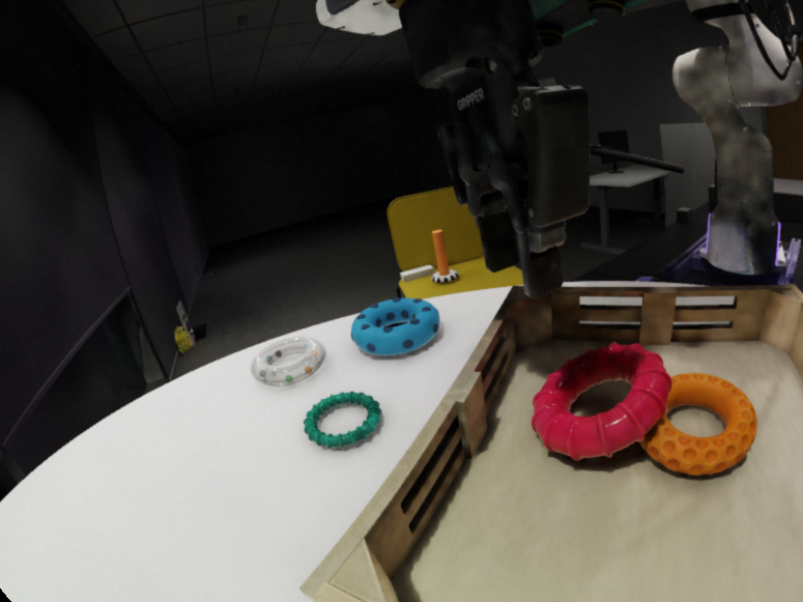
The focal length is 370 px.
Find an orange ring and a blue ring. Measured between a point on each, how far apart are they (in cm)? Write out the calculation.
Orange ring: pixel (710, 389), depth ~ 18.6 cm
Blue ring: pixel (419, 331), depth ~ 35.7 cm
Difference across the image ~ 19.9 cm
Depth difference = 35.7 - 18.6 = 17.1 cm
Total distance = sqrt(difference across the image**2 + depth difference**2) = sqrt(19.9**2 + 17.1**2) = 26.2 cm
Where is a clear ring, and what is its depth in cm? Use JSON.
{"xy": [296, 373], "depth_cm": 32.5}
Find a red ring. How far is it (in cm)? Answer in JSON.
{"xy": [615, 427], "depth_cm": 16.7}
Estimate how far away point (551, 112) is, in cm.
13.2
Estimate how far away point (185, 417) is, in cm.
28.8
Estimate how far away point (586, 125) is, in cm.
13.9
